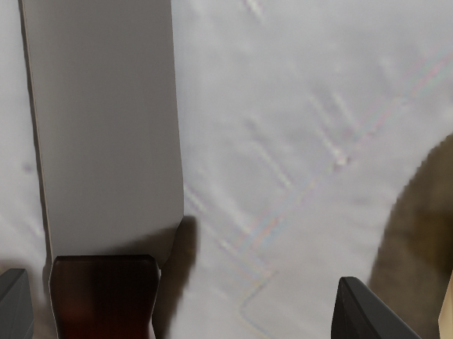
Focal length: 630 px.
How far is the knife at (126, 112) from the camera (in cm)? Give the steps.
True size ≈ 3.6 cm
Endpoints: (36, 122), (177, 107)
Apparent size = √((177 − 36)² + (122 − 107)²) = 142 px
Depth = focal length × true size / apparent size = 630 × 3.6 / 142 = 16.0 cm
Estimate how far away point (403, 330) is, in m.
0.087
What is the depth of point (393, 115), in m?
0.166
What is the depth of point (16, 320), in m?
0.102
